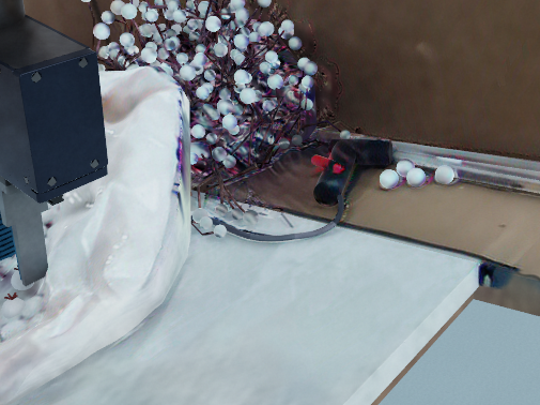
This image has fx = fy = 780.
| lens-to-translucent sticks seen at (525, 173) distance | 683 millimeters |
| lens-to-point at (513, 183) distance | 674 millimeters |
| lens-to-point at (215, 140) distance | 728 millimeters |
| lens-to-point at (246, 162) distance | 786 millimeters |
